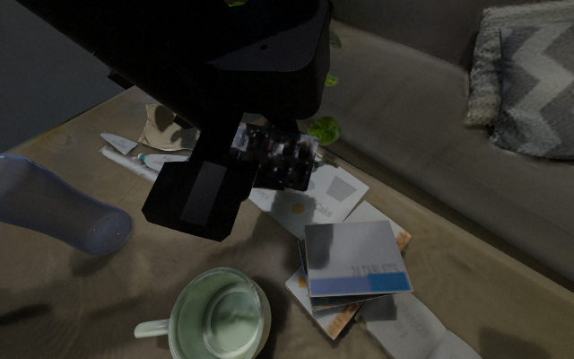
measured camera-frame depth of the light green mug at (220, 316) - 289 millimetres
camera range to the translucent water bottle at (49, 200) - 252 millimetres
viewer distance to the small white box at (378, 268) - 219 millimetres
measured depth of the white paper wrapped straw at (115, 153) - 472 millimetres
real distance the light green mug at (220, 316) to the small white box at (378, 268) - 216 millimetres
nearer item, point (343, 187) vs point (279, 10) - point (279, 10)
